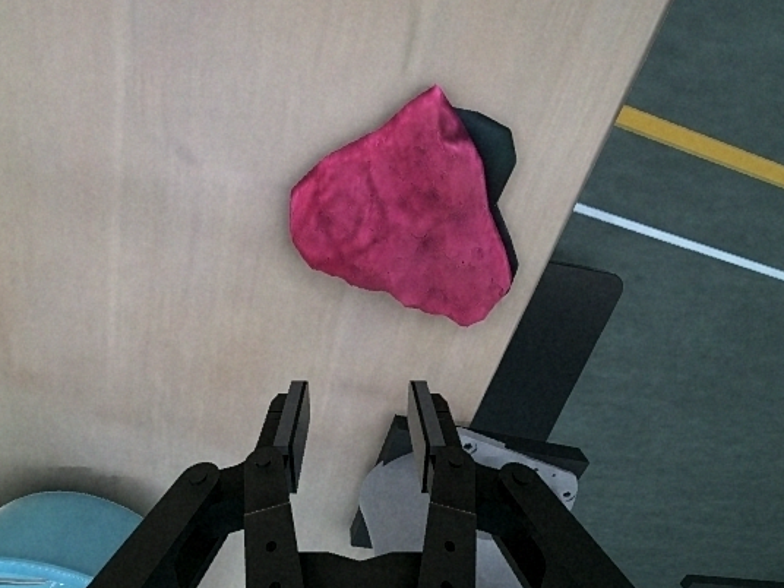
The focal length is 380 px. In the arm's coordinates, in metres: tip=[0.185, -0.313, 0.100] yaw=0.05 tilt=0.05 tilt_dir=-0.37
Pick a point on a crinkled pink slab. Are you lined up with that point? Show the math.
Crinkled pink slab: at (421, 176)
Going straight down, the gripper lands at: (349, 278)
Gap right in the picture ≈ 0.049 m
Gap up in the picture ≈ 0.075 m
Picture right, in the arm's axes = (cos(yaw), sin(yaw)) = (cos(0.05), sin(0.05)) = (0.999, 0.050)
Picture up, in the arm's axes = (-sin(yaw), cos(yaw)) = (-0.050, 0.999)
Move = gap right * picture right + gap up * picture up = 0.049 * (0.999, 0.050) + 0.075 * (-0.050, 0.999) = (0.045, 0.077) m
Target = tip + move = (0.185, -0.313) + (0.045, 0.077) = (0.230, -0.236) m
Length of the move = sqrt(0.045^2 + 0.077^2) = 0.089 m
Lined up (within 0.02 m)? 0.089 >= 0.02, so no
